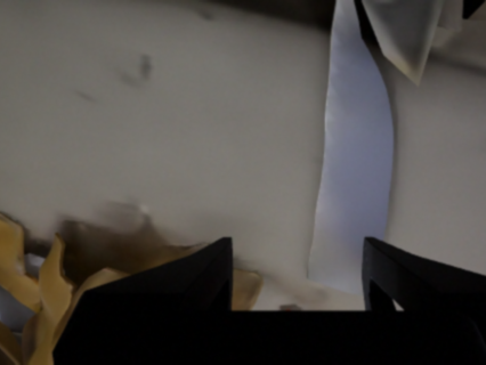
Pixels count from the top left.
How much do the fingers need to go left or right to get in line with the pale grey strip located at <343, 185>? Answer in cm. 2 centimetres to the right
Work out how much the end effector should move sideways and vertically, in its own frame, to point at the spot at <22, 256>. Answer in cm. 12 centimetres to the left / 4 centimetres down
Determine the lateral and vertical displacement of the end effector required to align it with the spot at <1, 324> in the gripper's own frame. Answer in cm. 14 centimetres to the left / 9 centimetres down
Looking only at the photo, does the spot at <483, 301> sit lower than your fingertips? yes
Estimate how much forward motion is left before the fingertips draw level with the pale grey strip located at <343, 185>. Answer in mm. 40 millimetres
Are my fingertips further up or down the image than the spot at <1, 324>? up
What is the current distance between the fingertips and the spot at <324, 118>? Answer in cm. 5 centimetres
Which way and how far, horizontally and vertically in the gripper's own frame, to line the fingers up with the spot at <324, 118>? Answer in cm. 1 centimetre to the right; 3 centimetres up
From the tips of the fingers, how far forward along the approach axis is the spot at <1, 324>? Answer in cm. 9 centimetres
